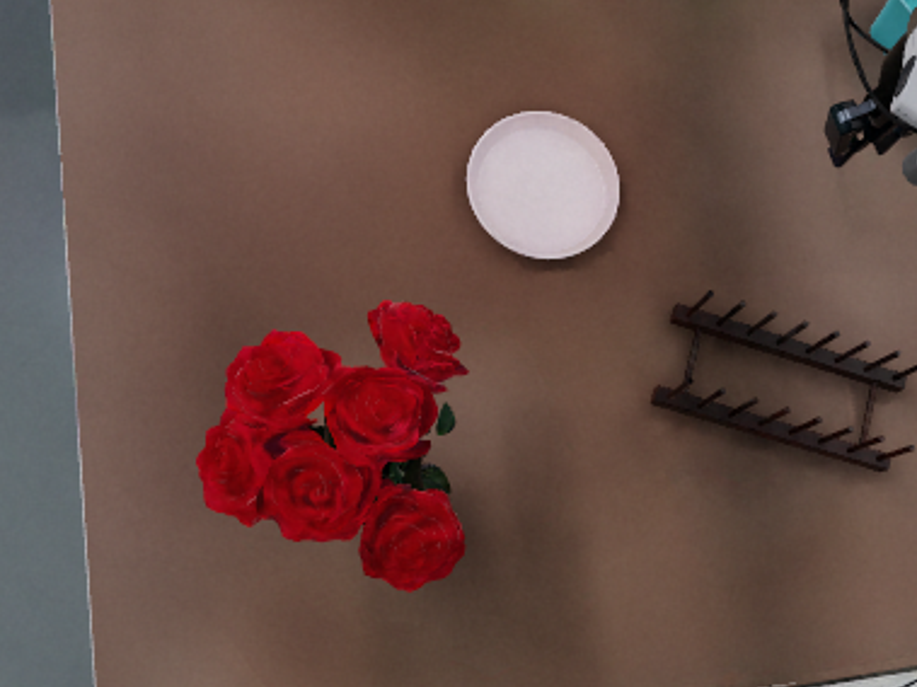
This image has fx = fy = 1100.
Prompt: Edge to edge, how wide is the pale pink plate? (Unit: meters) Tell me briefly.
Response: Maybe 0.18 meters.

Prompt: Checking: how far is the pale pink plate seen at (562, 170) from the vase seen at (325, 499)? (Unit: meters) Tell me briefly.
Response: Around 0.64 meters.

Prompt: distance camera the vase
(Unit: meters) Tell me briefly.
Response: It's roughly 0.85 meters from the lens.

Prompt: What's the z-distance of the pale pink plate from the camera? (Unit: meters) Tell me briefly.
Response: About 1.34 meters from the camera.

